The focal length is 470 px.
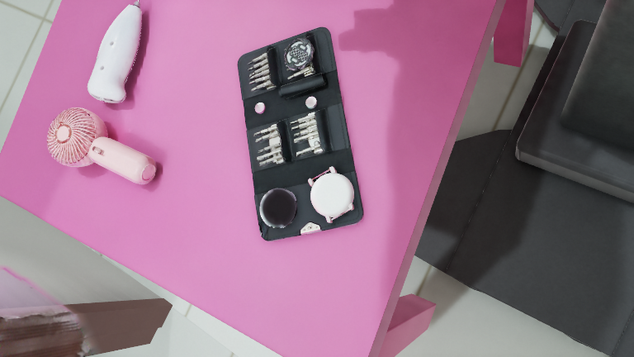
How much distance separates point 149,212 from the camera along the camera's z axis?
1.730 ft

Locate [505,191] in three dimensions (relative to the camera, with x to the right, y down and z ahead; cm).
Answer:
(30.9, 2.1, 77.7)

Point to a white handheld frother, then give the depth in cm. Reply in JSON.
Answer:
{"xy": [125, 54], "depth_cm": 54.9}

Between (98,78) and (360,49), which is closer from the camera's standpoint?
(360,49)

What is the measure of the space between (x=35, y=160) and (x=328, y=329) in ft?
1.439

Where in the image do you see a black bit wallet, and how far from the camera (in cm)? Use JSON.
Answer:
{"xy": [306, 148], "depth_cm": 46.9}

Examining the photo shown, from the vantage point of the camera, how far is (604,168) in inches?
26.09

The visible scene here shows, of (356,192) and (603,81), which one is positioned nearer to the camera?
(356,192)

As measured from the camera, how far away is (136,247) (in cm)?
52.5

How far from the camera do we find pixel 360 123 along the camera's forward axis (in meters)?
0.457

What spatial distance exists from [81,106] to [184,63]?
15.6 cm

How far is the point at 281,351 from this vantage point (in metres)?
0.445

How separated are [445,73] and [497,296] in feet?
1.506

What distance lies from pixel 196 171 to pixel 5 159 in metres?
0.303

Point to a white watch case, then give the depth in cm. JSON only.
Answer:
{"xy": [331, 197], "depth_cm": 44.1}

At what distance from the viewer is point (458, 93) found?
1.404 feet

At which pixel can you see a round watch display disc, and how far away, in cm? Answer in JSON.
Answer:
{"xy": [300, 57], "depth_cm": 48.0}

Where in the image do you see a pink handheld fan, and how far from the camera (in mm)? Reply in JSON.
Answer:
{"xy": [114, 154], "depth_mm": 516}

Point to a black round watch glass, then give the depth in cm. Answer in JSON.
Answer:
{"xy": [272, 207], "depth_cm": 46.7}

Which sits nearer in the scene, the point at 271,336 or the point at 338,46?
the point at 271,336

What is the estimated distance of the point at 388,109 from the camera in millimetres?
449

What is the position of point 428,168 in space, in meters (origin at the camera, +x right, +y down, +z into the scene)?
(0.100, -0.009, 0.426)

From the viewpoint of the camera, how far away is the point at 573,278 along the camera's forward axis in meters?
0.721
